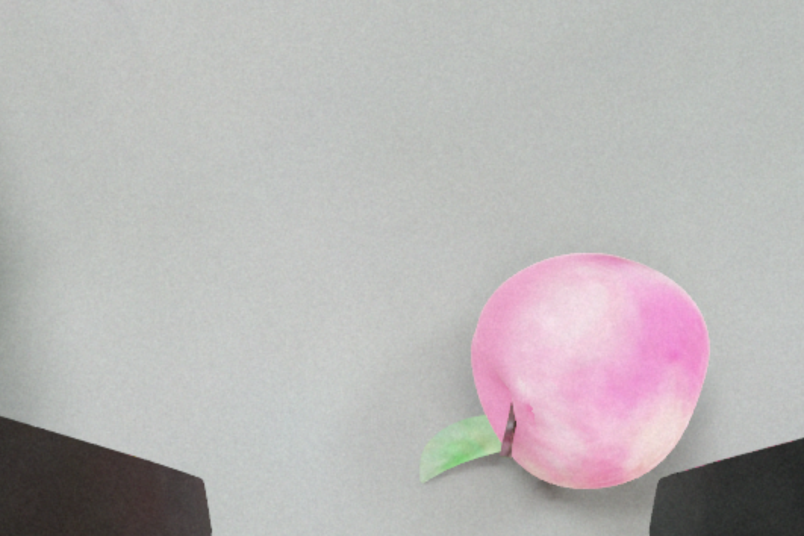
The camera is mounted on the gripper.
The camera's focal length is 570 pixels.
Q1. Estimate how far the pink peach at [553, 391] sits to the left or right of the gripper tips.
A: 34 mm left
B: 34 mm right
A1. B

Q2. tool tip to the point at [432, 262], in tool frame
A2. 4 mm right, 0 mm up, 158 mm forward

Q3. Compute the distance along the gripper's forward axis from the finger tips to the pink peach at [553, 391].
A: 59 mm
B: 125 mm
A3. A

